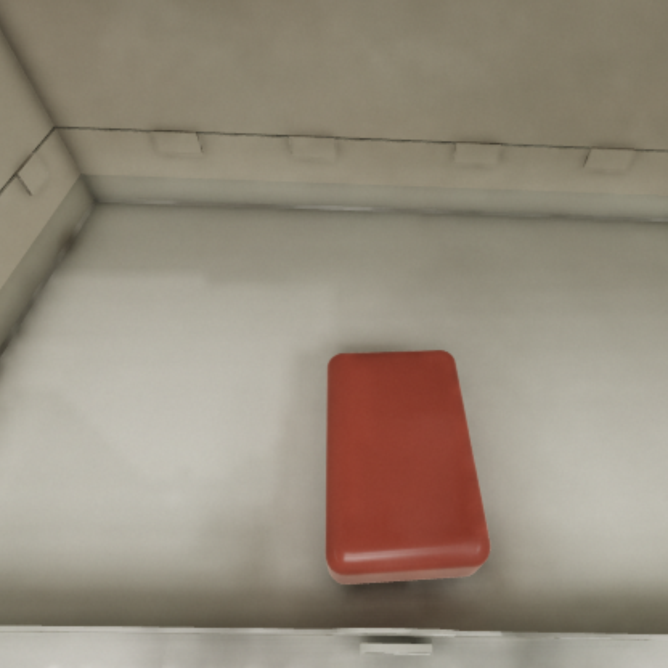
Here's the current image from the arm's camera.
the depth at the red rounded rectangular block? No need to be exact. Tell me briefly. Somewhere near 18 centimeters.
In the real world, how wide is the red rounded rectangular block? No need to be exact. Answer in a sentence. That'd be about 6 centimeters.
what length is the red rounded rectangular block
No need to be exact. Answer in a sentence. It's about 10 centimeters long.
